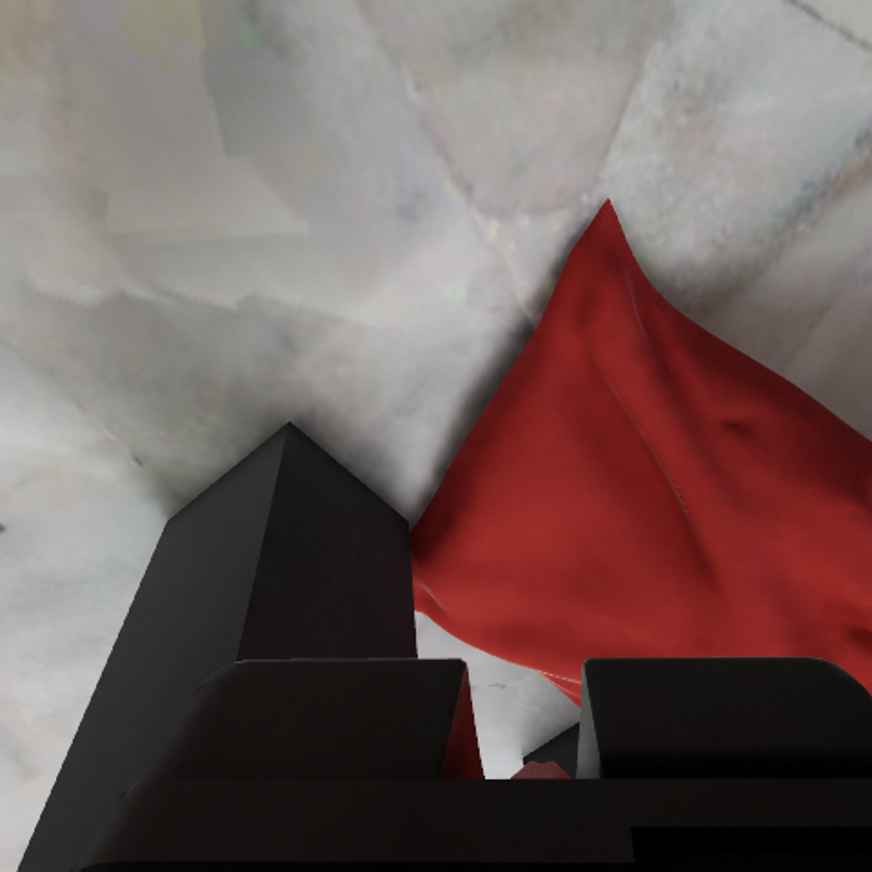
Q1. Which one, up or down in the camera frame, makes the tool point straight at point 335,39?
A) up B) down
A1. A

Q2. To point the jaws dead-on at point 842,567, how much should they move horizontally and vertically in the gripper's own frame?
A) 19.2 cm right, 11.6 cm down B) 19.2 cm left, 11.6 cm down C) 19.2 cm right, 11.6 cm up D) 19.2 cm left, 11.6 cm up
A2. A

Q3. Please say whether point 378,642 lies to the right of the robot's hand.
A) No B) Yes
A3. A

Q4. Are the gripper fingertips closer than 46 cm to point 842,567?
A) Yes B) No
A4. A

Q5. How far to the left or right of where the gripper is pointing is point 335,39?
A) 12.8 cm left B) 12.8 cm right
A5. A

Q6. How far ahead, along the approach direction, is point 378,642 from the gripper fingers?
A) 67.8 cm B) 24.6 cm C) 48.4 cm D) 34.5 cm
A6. B

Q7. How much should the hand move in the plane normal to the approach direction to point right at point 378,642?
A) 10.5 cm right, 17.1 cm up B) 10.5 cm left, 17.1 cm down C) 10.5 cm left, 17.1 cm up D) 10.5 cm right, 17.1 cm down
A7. B

